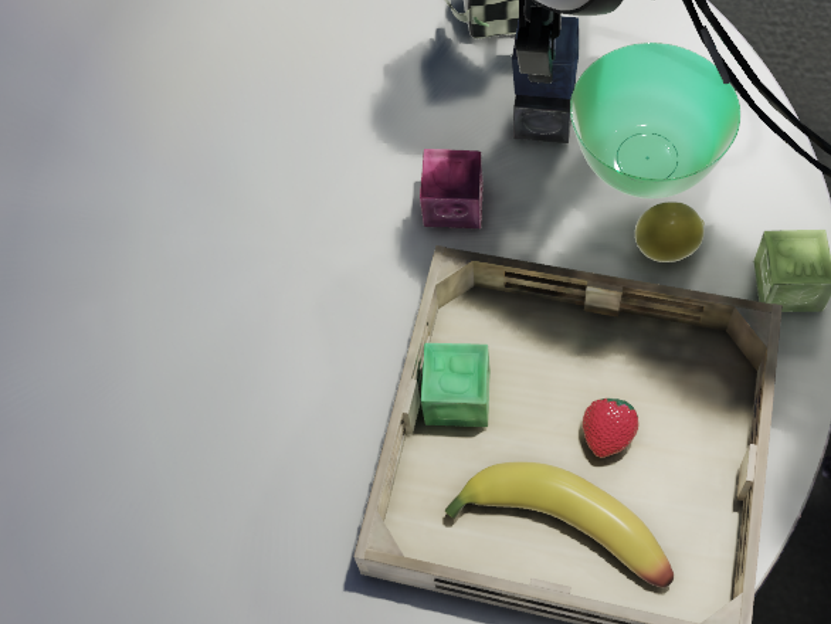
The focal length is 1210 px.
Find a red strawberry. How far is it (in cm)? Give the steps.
Position in the image: (603, 438)
Edges: (584, 433), (638, 416)
Size in the image = √((638 − 584)² + (433 − 416)²) = 57 px
Real size ≈ 4.7 cm
Depth = focal length × real size ÷ size in the image = 1210 × 4.7 ÷ 57 = 99.8 cm
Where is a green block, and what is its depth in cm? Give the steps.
Position in the image: (458, 385)
Edges: (455, 343), (455, 425)
Size in the image = 425 − 343 = 82 px
Real size ≈ 7.3 cm
Depth = focal length × real size ÷ size in the image = 1210 × 7.3 ÷ 82 = 107.7 cm
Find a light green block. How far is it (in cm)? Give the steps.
Position in the image: (800, 265)
Edges: (794, 230), (794, 312)
Size in the image = 312 − 230 = 82 px
Real size ≈ 7.4 cm
Depth = focal length × real size ÷ size in the image = 1210 × 7.4 ÷ 82 = 109.2 cm
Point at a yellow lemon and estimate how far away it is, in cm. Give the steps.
Position in the image: (664, 224)
Edges: (635, 231), (703, 231)
Size in the image = 703 − 635 = 68 px
Real size ≈ 5.9 cm
Depth = focal length × real size ÷ size in the image = 1210 × 5.9 ÷ 68 = 105.0 cm
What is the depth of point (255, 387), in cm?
107.0
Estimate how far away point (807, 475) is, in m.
0.991
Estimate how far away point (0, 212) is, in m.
1.189
